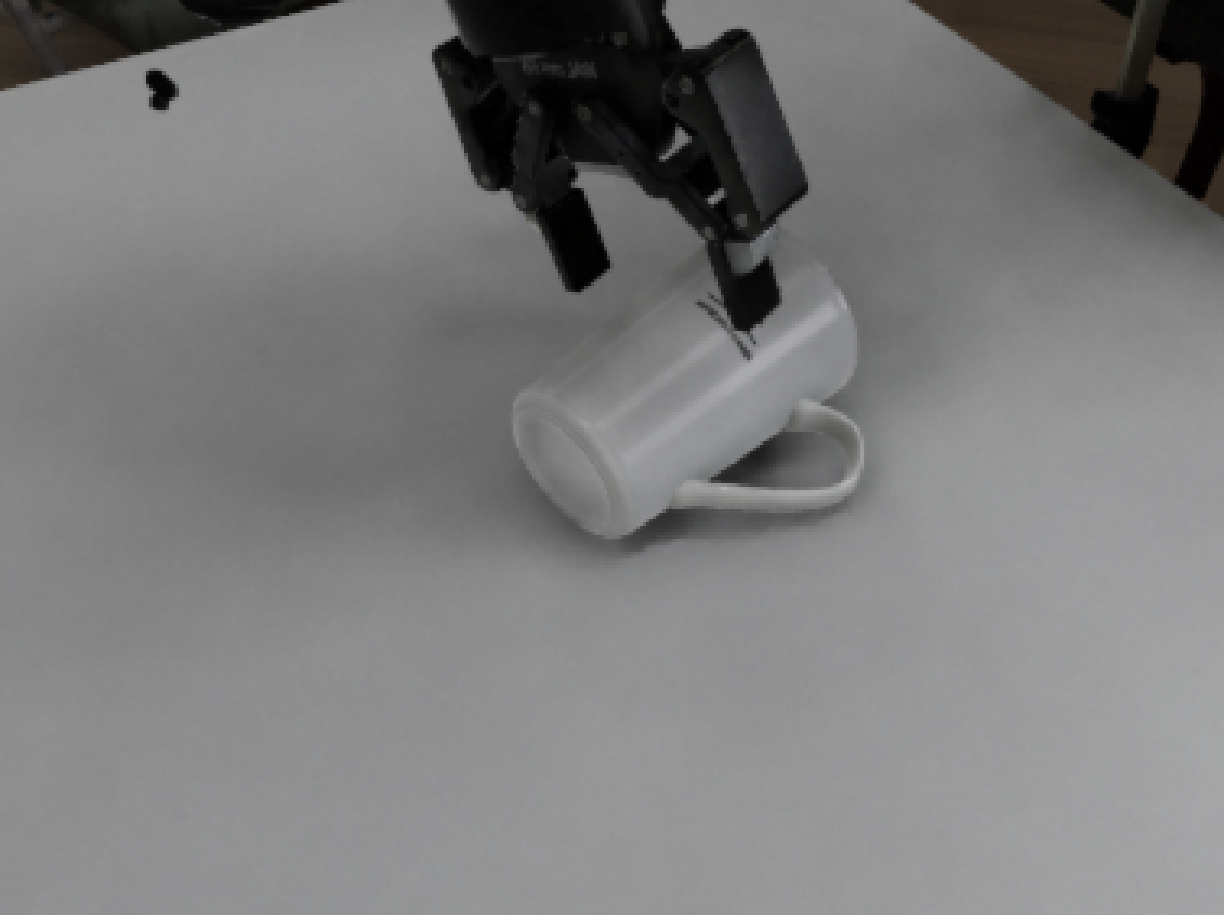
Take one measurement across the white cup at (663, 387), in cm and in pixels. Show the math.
Real size: about 14.4 cm
Opposite edges: (513, 409), (857, 360)
Size in pixels = sqrt((857 - 513)^2 + (409 - 360)^2) = 347 px
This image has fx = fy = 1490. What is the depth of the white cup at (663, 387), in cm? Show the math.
Distance from the camera = focal length * real size / size in pixels = 1490 * 14.4 / 347 = 61.8 cm
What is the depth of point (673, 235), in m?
0.749
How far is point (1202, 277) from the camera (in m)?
0.726
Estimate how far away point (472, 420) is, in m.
0.655
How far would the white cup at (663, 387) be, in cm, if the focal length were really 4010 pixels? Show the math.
Distance from the camera = focal length * real size / size in pixels = 4010 * 14.4 / 347 = 166.4 cm
